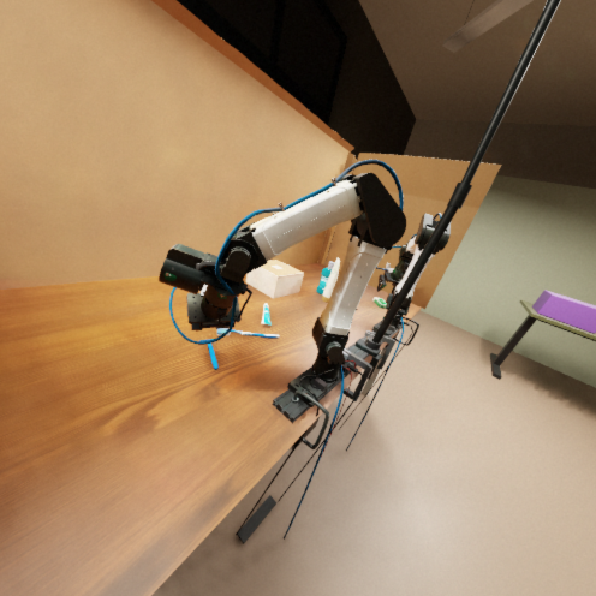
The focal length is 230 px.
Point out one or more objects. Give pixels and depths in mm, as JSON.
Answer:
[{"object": "white box", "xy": [268, 281], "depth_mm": 977}]

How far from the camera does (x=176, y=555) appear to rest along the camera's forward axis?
10.15 inches

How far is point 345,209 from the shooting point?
37.0 cm

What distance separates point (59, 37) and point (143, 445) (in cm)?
88.9

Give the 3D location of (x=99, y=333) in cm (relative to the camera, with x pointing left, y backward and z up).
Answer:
(47.8, -57.2, -9.0)

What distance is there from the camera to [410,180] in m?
1.277

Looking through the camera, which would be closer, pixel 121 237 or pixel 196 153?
pixel 121 237

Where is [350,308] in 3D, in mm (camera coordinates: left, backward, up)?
(-113, -460, -23)

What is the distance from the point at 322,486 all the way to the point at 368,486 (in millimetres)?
235

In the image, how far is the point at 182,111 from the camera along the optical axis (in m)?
0.781

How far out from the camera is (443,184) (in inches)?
46.39

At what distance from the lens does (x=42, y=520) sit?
0.877 ft

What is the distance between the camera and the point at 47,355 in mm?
484

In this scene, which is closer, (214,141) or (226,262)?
(226,262)

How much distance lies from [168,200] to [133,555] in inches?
36.14

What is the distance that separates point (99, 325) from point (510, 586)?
1741 millimetres

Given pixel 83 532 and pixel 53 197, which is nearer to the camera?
pixel 83 532

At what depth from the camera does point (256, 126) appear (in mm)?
974
